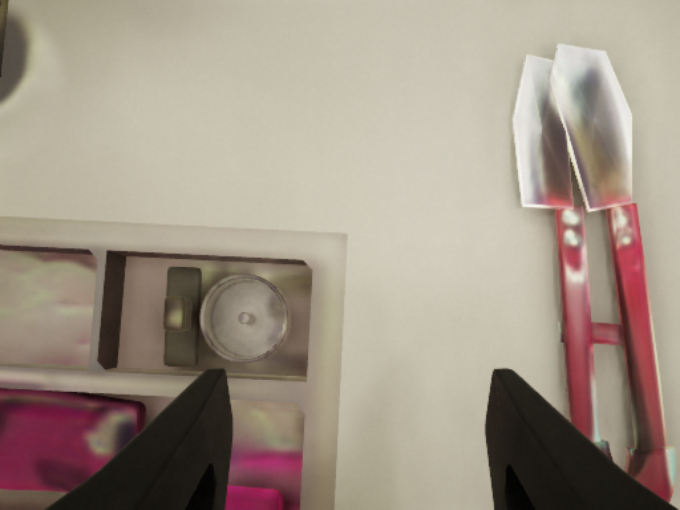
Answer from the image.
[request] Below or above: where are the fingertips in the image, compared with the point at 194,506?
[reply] The fingertips appear above the point at 194,506 in the image.
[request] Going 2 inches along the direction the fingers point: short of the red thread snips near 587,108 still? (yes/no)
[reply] Yes.
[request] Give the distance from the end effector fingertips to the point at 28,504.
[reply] 4.3 inches.
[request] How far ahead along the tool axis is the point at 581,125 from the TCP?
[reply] About 2.8 inches.
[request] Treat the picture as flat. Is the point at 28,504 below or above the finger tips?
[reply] In the picture, the point at 28,504 is below the finger tips.
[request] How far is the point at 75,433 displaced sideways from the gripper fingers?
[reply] Approximately 2.7 inches left.
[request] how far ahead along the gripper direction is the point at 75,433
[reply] Looks like 1.3 inches.
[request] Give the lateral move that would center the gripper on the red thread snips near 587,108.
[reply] Roughly 2.1 inches right for the red thread snips near 587,108.
